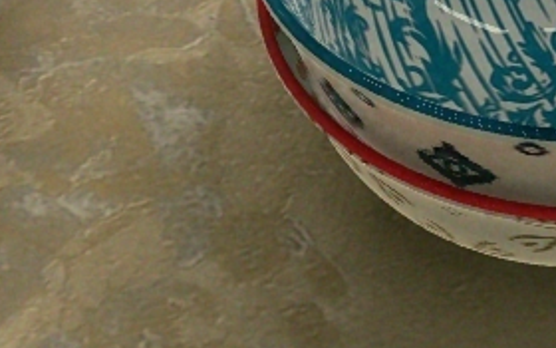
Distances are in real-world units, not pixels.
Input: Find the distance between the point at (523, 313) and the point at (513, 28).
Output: Estimated: 6.3 cm.
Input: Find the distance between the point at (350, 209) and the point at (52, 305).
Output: Estimated: 6.9 cm.
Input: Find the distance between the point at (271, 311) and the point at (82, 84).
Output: Estimated: 8.4 cm.
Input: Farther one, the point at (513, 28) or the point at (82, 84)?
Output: The farther one is the point at (82, 84).
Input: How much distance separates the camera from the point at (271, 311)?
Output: Estimated at 23.1 cm.
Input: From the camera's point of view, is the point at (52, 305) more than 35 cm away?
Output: no
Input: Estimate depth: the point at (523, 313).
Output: That's 22.4 cm.
